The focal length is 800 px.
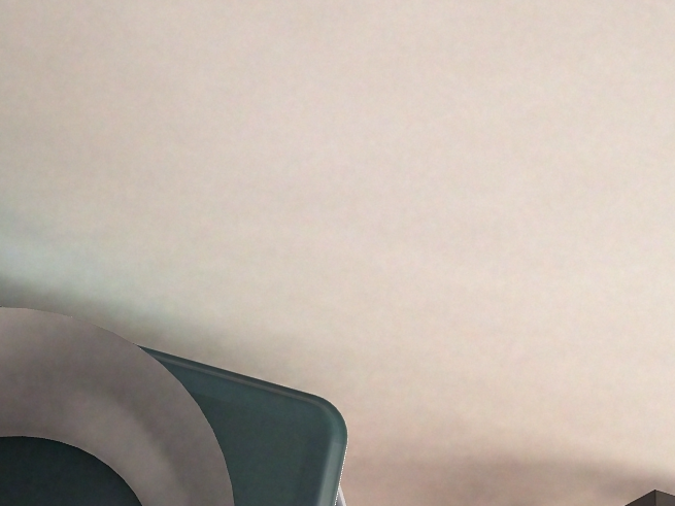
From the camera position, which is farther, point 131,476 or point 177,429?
point 131,476

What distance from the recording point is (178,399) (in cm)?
39.2

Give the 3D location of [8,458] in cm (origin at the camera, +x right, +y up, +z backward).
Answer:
(-17.2, -10.7, -43.5)

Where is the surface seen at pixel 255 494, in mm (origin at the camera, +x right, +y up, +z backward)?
(-46, -134, -454)

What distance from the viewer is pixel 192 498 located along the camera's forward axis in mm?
412

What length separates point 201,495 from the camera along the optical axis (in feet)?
1.318

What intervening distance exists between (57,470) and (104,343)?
0.089 meters

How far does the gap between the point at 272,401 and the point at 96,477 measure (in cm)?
10.5

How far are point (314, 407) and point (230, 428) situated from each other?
0.170 feet

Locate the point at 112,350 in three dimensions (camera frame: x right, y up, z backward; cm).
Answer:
(-10.9, -4.7, -39.9)

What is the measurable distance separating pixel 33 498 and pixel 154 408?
81mm

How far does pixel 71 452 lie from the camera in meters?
0.444

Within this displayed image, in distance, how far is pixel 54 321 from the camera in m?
0.390

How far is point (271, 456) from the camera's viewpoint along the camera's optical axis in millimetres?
468

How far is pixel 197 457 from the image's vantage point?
0.398 m

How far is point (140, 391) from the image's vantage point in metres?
0.411

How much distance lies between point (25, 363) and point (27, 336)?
25 mm

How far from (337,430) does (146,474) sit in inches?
4.51

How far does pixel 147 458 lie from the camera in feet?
1.417
